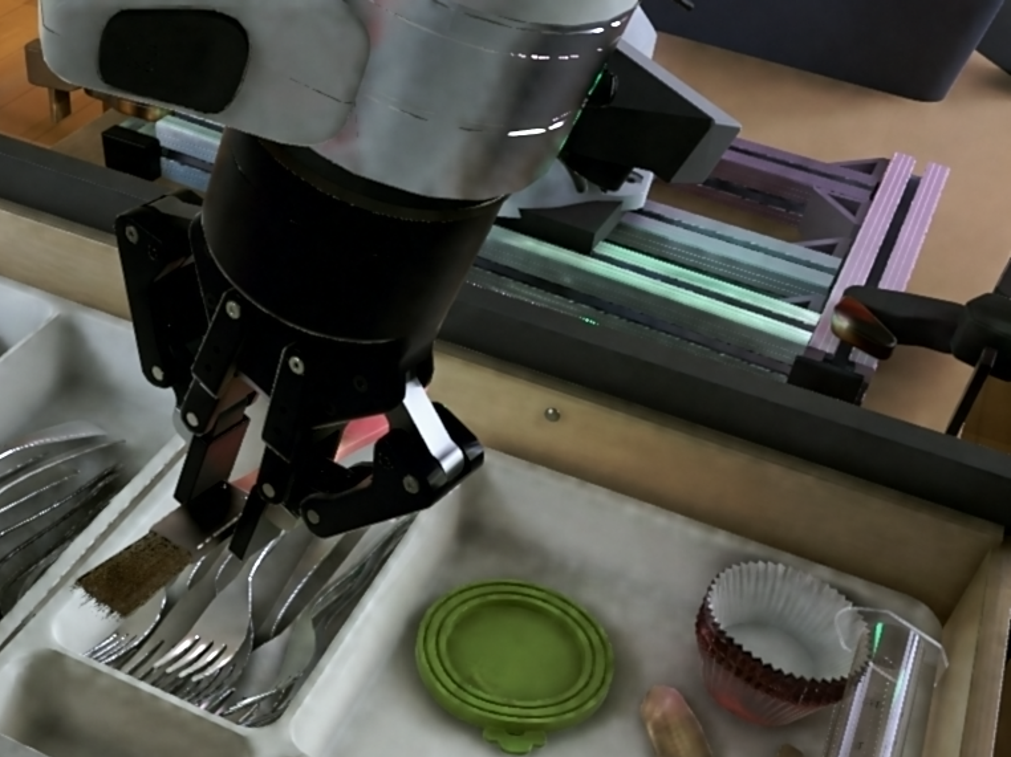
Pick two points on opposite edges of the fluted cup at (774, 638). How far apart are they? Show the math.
Physical size ≈ 7.7 cm
Endpoints: (751, 722), (794, 570)
Apparent size = √((794 − 751)² + (722 − 570)²) = 158 px
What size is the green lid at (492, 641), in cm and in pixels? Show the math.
Physical size ≈ 9.6 cm
Endpoints: (438, 599), (589, 716)
Apparent size = √((589 − 438)² + (716 − 599)²) = 191 px
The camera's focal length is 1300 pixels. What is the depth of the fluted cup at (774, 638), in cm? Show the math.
Distance from the camera = focal length × physical size / apparent size = 1300 × 7.7 / 158 = 63.4 cm
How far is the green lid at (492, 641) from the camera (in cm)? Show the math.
Distance from the camera = focal length × physical size / apparent size = 1300 × 9.6 / 191 = 65.3 cm
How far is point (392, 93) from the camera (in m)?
0.274
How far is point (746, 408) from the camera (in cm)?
61.4
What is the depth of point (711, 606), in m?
0.597
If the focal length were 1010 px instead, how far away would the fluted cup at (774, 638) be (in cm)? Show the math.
Distance from the camera = focal length × physical size / apparent size = 1010 × 7.7 / 158 = 49.2 cm
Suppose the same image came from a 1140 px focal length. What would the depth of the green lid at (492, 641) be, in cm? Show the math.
Distance from the camera = focal length × physical size / apparent size = 1140 × 9.6 / 191 = 57.3 cm
